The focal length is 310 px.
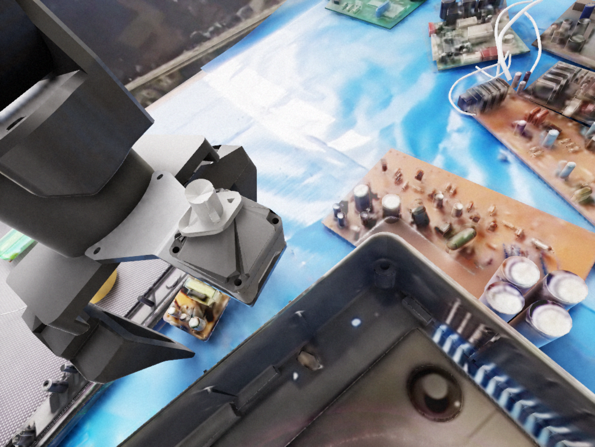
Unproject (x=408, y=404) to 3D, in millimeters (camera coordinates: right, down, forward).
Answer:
(56, 91, 158)

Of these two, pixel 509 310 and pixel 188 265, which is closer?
pixel 188 265

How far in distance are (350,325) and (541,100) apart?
0.231m

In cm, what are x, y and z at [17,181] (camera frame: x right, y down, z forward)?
(-9.0, -1.3, 10.1)

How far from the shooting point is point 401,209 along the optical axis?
226mm

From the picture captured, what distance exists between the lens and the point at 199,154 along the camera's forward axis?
15.1 centimetres

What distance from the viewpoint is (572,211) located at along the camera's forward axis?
201 mm

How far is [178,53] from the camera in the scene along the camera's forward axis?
21.29 inches

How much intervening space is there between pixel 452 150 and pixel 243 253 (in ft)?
0.731

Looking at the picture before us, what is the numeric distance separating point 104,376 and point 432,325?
16.0 centimetres

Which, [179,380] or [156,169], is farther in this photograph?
[179,380]

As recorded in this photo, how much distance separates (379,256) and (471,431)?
90mm

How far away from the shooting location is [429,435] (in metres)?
0.149

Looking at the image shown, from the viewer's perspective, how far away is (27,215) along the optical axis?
0.375ft

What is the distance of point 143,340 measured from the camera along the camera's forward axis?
0.502 ft

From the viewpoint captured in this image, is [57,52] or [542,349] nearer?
[57,52]

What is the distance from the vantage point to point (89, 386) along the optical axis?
0.203 m
